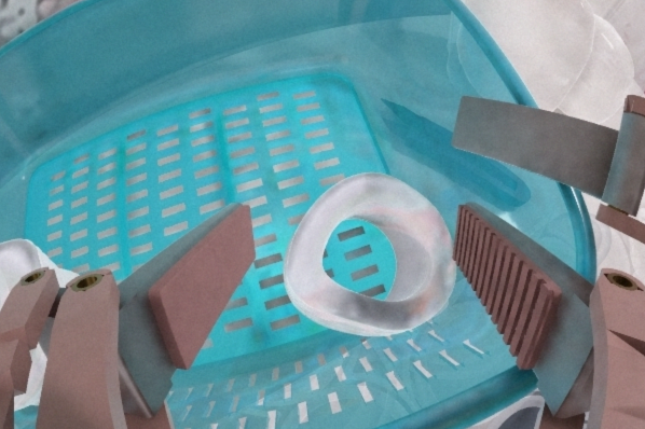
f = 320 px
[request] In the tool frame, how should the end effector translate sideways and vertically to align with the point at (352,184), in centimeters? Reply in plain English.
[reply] The in-plane displacement from the gripper axis to the point at (352,184) amounts to 0.1cm to the left and 1.0cm up.
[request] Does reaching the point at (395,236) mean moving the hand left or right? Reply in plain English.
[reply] With respect to the fingers, the point at (395,236) is located on the right.
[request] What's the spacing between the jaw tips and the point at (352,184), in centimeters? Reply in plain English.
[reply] The distance separating the point at (352,184) from the fingertips is 1.9cm.
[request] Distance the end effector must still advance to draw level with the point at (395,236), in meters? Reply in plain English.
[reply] Looking down the gripper's axis, the fingertips are behind the point at (395,236) by 0.031m.
